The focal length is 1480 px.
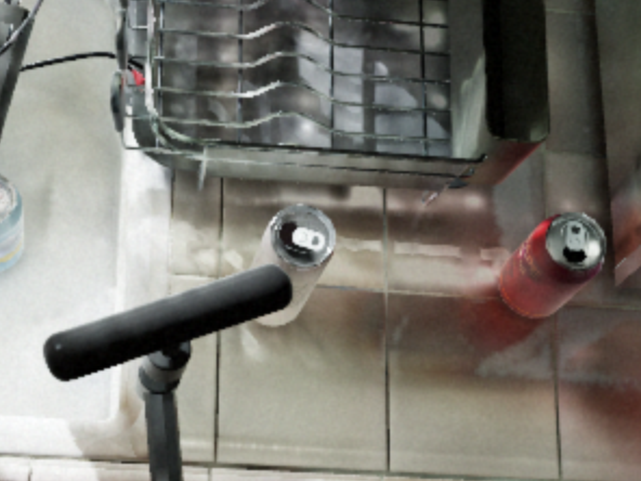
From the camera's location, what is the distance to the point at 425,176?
4.361 feet

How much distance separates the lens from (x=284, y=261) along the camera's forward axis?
118.8 centimetres

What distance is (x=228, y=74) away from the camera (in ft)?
4.58

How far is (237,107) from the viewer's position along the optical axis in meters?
1.39

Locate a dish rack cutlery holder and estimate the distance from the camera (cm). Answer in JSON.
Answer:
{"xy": [516, 79], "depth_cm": 136.9}

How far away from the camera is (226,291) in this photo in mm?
983

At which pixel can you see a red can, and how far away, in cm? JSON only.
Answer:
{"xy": [538, 263], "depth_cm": 129.4}

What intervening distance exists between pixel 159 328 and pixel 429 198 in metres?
0.48

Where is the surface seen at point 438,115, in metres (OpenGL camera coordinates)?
(0.113, 0.119, -1.427)

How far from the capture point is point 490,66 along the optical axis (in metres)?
1.41

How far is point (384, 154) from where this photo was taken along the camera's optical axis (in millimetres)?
1279

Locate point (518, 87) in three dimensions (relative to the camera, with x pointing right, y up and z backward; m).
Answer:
(0.180, 0.138, -1.361)

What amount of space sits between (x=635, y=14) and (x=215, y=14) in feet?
1.29

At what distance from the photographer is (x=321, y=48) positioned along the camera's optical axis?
1.43 meters
